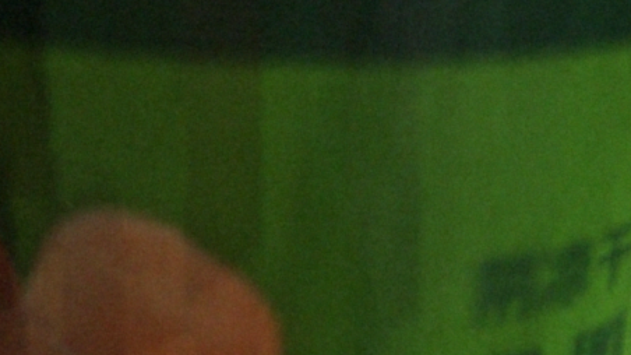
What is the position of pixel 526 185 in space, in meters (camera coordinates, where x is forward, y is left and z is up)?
(0.074, -0.015, -0.001)

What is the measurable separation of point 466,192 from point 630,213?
18 mm

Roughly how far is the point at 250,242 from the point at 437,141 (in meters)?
0.015

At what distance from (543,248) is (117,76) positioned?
33mm

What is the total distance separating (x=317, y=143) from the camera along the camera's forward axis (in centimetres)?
6.9

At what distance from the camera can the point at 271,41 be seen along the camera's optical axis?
6.7 centimetres

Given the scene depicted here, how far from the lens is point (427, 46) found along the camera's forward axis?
0.223ft

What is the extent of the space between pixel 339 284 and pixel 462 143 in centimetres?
1.3

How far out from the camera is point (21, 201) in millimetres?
79

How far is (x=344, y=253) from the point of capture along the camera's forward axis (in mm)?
71

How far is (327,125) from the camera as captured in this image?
69mm

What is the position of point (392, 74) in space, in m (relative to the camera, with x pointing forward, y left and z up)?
(0.068, -0.005, 0.007)

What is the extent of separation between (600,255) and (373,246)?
2.0 cm

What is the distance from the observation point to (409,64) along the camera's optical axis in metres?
0.068

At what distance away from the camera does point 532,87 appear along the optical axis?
7.1 cm

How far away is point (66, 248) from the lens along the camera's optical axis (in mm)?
77

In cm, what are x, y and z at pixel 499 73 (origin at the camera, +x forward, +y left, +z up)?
(7.0, -1.2, 0.7)
